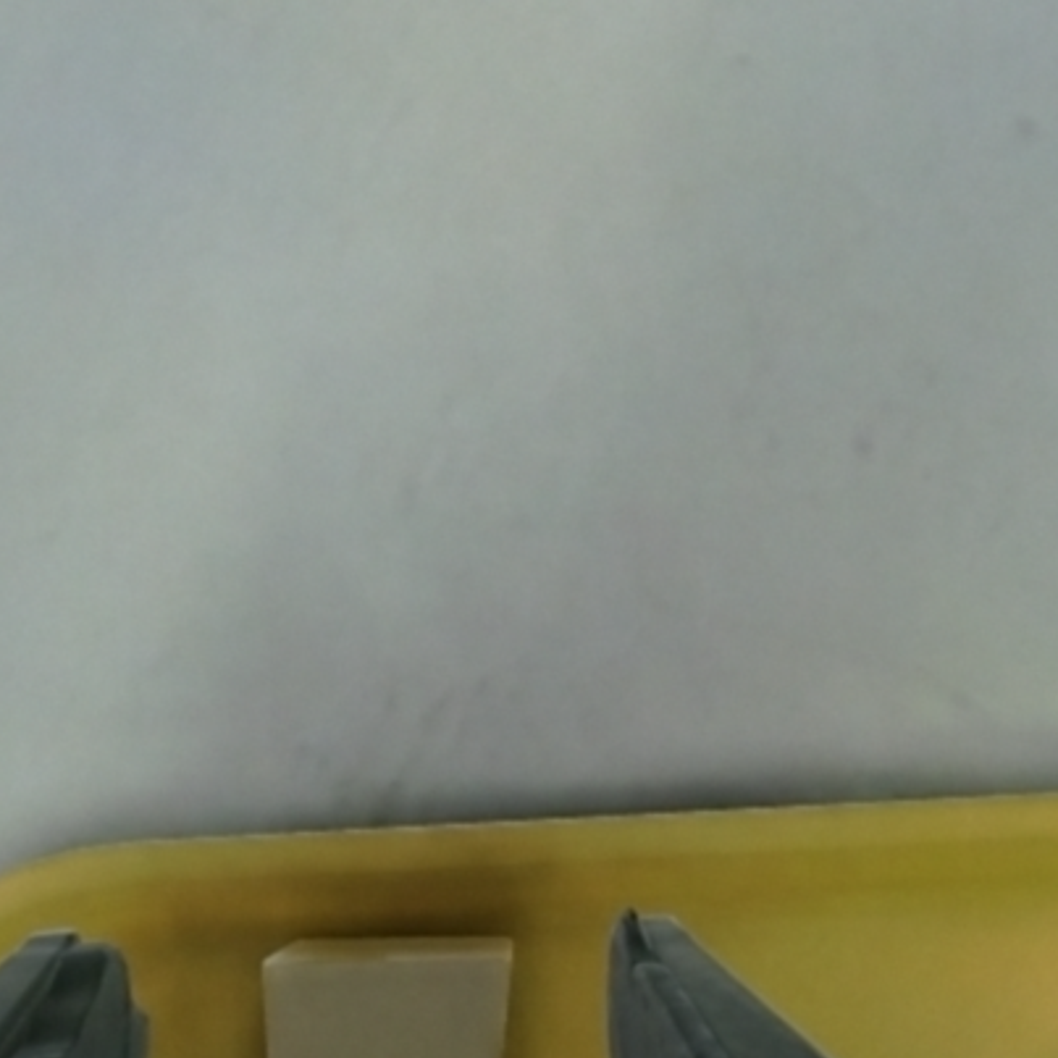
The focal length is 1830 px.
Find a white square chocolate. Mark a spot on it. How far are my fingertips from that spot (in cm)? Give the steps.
Where the fingertips would meet: pixel (363, 893), depth ≈ 14.0 cm
White square chocolate: pixel (360, 1006), depth ≈ 15.5 cm
Ahead = object depth − fingertip depth = 15.5 − 14.0 = 1.5 cm
Right of the fingertips ≈ 0.0 cm
Down from the fingertips ≈ 1.1 cm
Distance = √(ahead² + right² + down²) = √(1.5² + 0.0² + 1.1²) = 1.9 cm
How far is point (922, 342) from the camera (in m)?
0.185
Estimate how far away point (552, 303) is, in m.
0.186
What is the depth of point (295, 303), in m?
0.187
